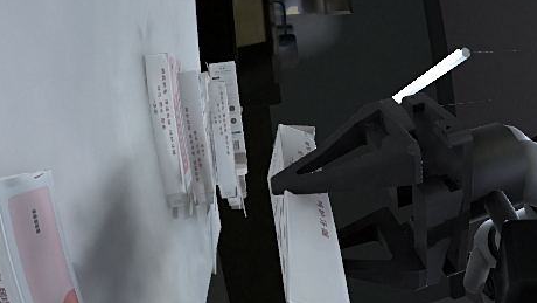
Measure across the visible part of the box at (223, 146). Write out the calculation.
Actual size ≈ 18.9 cm
Edges: (216, 82), (229, 197)
Size in the image = √((229 - 216)² + (197 - 82)²) = 116 px
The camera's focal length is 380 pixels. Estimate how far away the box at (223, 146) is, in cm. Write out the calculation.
Distance from the camera = focal length × actual size / size in the image = 380 × 18.9 / 116 = 61.9 cm
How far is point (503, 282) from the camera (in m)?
0.14
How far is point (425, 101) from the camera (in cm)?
21.3
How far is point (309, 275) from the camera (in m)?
0.14
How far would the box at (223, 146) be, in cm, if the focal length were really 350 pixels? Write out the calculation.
Distance from the camera = focal length × actual size / size in the image = 350 × 18.9 / 116 = 57.0 cm
